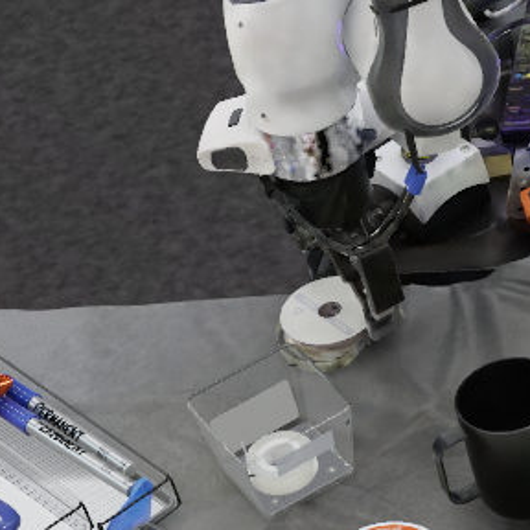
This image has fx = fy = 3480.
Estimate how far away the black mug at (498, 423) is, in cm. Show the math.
Physical size: about 12.1 cm
Edges: (487, 364), (518, 522)
Size in the image = sqrt((518 - 487)^2 + (522 - 364)^2) = 161 px
Depth = focal length * physical size / size in the image = 3480 * 12.1 / 161 = 261.5 cm
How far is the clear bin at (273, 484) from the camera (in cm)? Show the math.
Physical size: about 11.6 cm
Edges: (246, 364), (318, 492)
Size in the image = sqrt((318 - 246)^2 + (492 - 364)^2) = 147 px
Depth = focal length * physical size / size in the image = 3480 * 11.6 / 147 = 274.6 cm
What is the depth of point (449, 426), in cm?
272.8
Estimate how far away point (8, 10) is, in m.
4.579
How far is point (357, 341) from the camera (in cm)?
281.7
